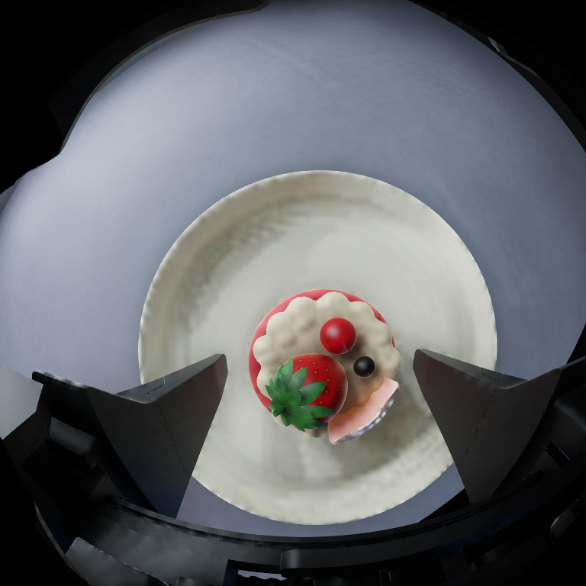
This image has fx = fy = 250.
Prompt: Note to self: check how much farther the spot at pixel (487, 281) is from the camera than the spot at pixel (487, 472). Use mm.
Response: 89 millimeters

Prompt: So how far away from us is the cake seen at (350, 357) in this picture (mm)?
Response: 87 millimeters

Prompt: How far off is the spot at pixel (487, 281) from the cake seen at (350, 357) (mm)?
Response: 128 millimeters

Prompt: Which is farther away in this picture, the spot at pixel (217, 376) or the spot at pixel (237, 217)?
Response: The spot at pixel (237, 217)

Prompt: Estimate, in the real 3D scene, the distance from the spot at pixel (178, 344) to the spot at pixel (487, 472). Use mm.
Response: 156 millimeters

